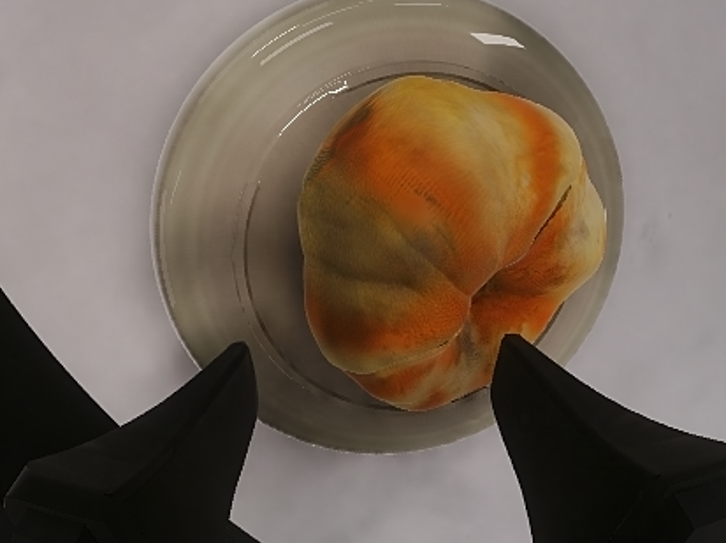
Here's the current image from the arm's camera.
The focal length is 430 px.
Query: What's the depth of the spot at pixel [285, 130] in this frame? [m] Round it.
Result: I'd estimate 0.13 m.
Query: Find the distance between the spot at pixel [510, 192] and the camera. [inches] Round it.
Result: Roughly 4 in from the viewpoint.
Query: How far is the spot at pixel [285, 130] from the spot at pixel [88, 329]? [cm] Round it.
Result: About 13 cm, straight-line.
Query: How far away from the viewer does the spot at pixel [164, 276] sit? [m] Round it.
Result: Roughly 0.14 m from the viewpoint.
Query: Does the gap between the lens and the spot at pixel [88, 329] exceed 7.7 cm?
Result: Yep
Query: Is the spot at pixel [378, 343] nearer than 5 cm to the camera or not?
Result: Nope
